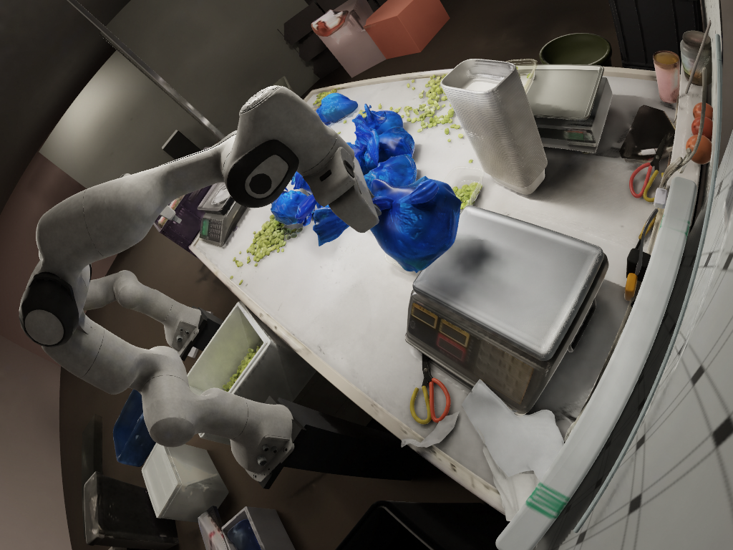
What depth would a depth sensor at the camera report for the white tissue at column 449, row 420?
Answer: Approximately 67.4 cm
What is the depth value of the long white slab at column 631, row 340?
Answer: Approximately 35.9 cm
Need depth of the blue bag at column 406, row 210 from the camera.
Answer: Approximately 63.7 cm
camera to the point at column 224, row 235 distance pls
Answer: Approximately 161.4 cm
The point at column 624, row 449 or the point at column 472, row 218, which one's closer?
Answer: The point at column 624, row 449
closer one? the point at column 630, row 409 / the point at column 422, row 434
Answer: The point at column 630, row 409
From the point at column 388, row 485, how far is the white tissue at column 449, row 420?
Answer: Approximately 96.8 cm
